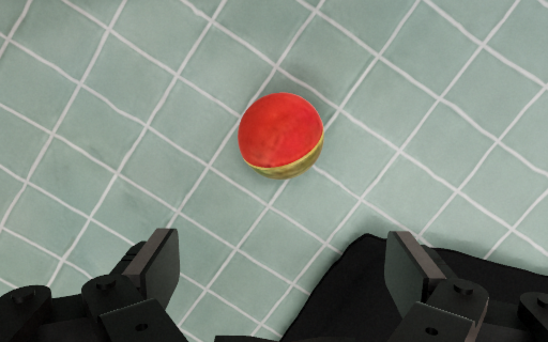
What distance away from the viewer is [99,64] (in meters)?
0.242

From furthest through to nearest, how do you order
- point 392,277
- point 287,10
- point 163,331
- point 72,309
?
point 287,10, point 392,277, point 72,309, point 163,331

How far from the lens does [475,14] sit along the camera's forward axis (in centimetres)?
23.2

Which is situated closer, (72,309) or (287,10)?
(72,309)

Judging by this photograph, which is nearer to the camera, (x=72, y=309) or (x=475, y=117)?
(x=72, y=309)

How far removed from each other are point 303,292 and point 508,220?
0.142 meters

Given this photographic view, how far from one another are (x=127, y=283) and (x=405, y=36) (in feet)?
0.666

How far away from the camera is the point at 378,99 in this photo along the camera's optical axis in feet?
0.800

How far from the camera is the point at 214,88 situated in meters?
0.244

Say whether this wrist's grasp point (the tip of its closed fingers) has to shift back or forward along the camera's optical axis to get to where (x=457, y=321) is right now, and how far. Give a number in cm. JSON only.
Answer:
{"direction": "back", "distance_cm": 7.1}

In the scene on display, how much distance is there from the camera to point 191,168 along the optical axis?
258mm

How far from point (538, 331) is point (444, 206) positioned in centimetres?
17.3

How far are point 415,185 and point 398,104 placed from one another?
53mm

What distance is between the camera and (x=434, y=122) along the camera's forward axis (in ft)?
0.809

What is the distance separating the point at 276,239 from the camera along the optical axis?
267 millimetres

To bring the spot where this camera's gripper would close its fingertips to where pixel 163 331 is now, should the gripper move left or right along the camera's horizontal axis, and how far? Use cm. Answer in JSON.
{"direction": "left", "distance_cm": 2.5}

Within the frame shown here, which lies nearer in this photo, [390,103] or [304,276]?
[390,103]

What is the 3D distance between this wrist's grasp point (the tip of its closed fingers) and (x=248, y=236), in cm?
11.4

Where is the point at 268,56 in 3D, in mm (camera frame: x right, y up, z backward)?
(-3, 68, -238)

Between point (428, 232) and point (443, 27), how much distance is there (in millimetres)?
127

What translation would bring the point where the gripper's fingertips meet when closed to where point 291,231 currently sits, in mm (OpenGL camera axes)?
(9, -10, -110)

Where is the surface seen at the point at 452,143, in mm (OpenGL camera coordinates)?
(110, 17, -249)

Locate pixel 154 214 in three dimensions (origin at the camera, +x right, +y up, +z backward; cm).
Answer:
(-7.9, -2.9, -26.6)

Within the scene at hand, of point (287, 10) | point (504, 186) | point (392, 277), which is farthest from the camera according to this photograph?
point (504, 186)

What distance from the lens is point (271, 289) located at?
0.277 m

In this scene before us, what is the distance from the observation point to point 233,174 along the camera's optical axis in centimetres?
25.8

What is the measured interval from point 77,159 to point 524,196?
286 millimetres
